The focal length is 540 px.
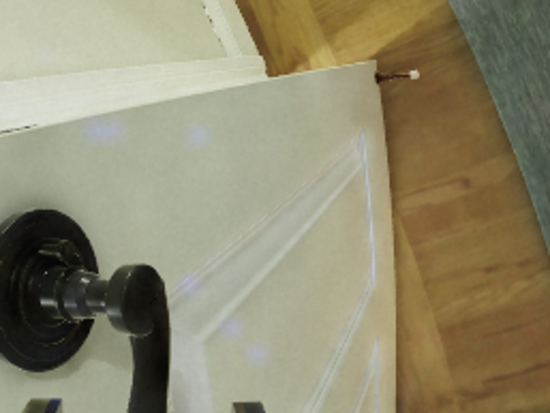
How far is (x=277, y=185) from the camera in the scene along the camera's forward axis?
450mm

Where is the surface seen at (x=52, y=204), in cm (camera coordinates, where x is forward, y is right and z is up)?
(20.7, -9.0, 0.0)

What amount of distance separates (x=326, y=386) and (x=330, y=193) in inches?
8.80

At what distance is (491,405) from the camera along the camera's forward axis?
111.3 centimetres

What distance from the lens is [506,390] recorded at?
3.584 feet

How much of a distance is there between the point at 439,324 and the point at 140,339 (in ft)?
3.37

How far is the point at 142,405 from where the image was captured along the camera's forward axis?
0.18m

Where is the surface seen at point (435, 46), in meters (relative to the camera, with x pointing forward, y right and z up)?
(0.959, 0.309, 0.291)

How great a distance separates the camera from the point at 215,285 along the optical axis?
1.181 ft

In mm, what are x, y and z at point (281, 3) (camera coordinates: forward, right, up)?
(1032, 22, 403)

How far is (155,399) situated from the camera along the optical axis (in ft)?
0.59

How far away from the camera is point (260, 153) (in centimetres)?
41.7

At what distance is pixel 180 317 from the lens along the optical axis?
0.32m

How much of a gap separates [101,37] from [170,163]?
424mm

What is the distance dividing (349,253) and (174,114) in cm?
44.5

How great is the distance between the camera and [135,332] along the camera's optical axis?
17.3 centimetres
